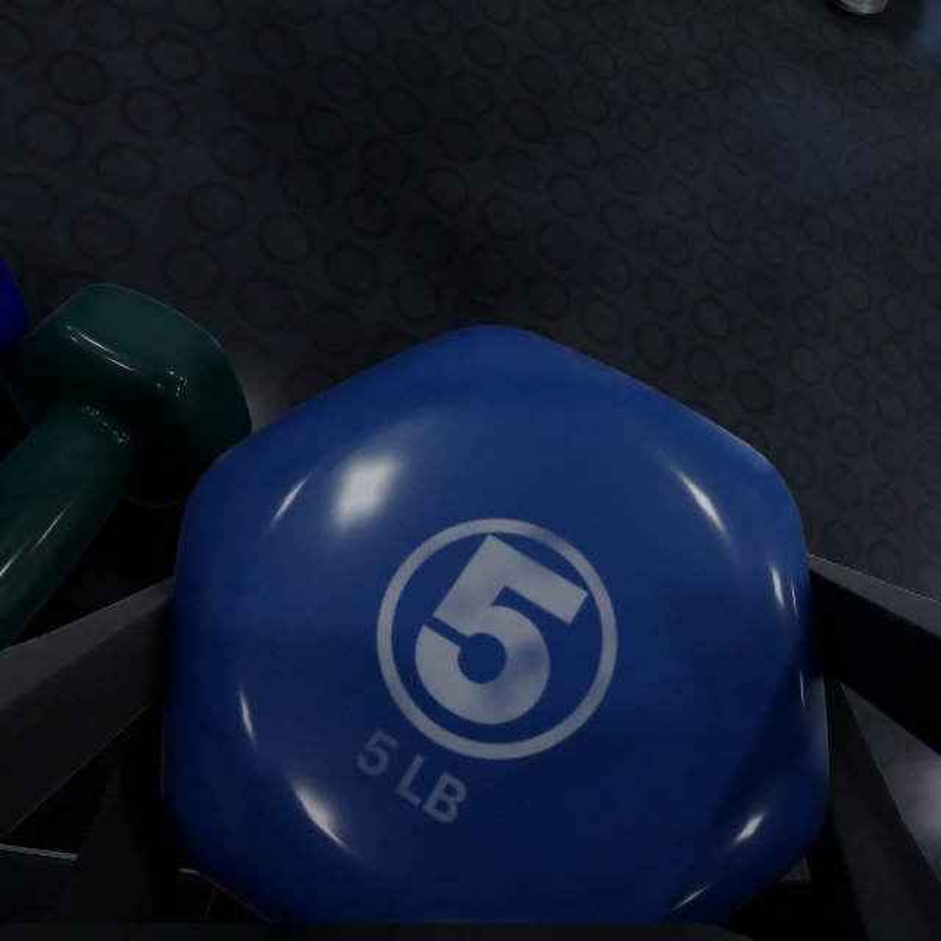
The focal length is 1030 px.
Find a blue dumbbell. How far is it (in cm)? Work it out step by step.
Position in the image: (358, 585)
Opposite edges: (169, 622), (815, 627)
Span in pixels = √((815 − 169)² + (627 − 622)²) = 646 px
Real span ≈ 6.6 cm
Depth = focal length × real span ÷ span in pixels = 1030 × 6.6 ÷ 646 = 10.5 cm
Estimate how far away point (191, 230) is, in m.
0.467
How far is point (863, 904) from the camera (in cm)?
10.1
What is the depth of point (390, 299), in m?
0.501
